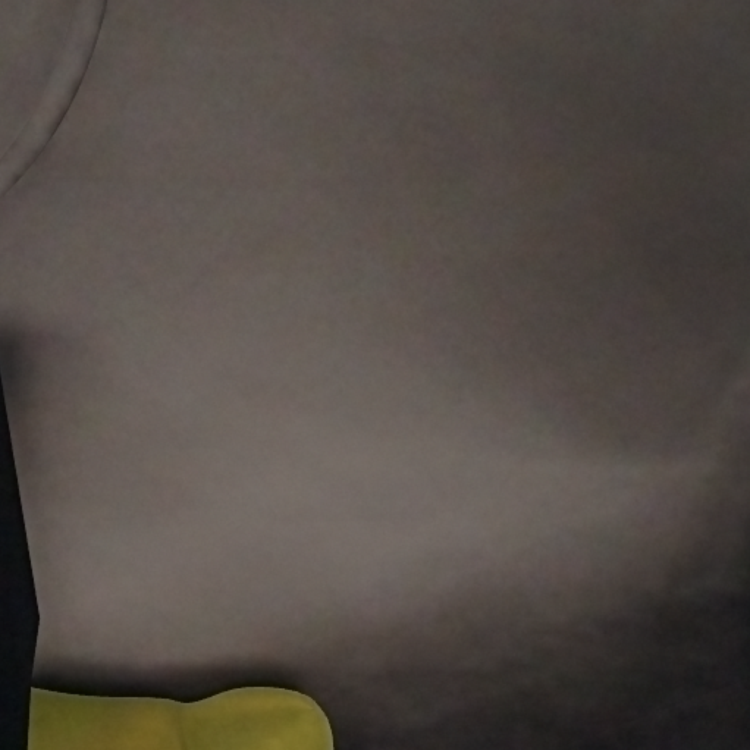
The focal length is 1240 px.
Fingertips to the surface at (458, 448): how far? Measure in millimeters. ~13mm
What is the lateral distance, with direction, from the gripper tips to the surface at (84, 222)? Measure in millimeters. 20mm left
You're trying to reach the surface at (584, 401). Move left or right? right
